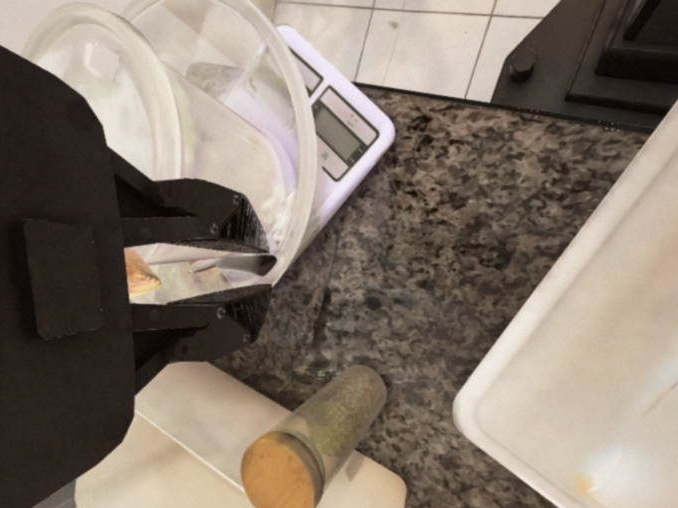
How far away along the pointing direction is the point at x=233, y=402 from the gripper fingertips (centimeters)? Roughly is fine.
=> 9 cm or so.
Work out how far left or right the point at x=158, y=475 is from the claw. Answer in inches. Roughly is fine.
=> Approximately 8 in to the left.
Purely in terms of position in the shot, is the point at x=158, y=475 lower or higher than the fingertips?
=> The point at x=158, y=475 is lower in the shot.
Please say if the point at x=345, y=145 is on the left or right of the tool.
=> I'd say right.
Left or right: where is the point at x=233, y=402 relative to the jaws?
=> Easy: left.
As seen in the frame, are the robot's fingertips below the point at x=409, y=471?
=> No.
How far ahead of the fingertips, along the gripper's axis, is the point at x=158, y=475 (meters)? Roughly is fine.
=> Approx. 0.12 m.
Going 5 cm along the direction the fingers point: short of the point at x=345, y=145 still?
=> Yes.
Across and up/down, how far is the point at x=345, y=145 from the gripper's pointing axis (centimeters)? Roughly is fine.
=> Shift 5 cm to the right and 11 cm up.
